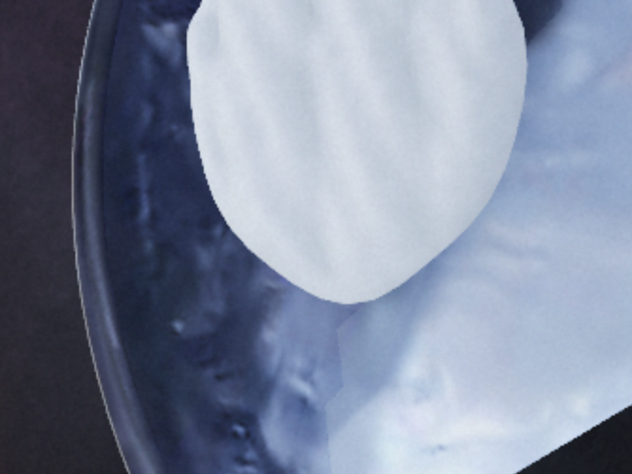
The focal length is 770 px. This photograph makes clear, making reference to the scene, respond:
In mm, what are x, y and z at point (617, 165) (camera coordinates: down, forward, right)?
(-21, 234, 86)

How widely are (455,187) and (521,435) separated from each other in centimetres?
7.0

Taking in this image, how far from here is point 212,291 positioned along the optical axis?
0.272m

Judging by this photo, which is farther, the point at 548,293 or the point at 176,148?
the point at 176,148

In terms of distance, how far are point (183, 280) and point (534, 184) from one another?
12.1cm

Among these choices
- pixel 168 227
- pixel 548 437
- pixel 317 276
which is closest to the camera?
pixel 548 437

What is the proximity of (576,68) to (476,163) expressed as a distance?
0.155 ft

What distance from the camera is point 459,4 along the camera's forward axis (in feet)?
0.721

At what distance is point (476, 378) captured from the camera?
0.754 feet

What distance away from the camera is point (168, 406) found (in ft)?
0.842

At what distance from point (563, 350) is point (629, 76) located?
0.082 m

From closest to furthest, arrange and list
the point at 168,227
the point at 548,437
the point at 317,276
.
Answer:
the point at 548,437, the point at 317,276, the point at 168,227

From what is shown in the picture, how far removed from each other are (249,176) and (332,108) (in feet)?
0.103

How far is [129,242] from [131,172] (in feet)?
0.086

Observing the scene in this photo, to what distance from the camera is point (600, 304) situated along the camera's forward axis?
226mm

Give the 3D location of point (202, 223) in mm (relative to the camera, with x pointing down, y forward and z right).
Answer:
(-5, 278, -41)

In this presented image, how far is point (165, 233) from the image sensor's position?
0.906ft

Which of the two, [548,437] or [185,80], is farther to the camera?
[185,80]

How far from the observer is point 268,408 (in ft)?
0.852

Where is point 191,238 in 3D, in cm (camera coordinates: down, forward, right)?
(0.1, 27.7, -4.6)

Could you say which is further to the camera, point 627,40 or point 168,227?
point 168,227

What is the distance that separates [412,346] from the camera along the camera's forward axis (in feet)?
0.784

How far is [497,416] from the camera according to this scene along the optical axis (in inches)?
8.86
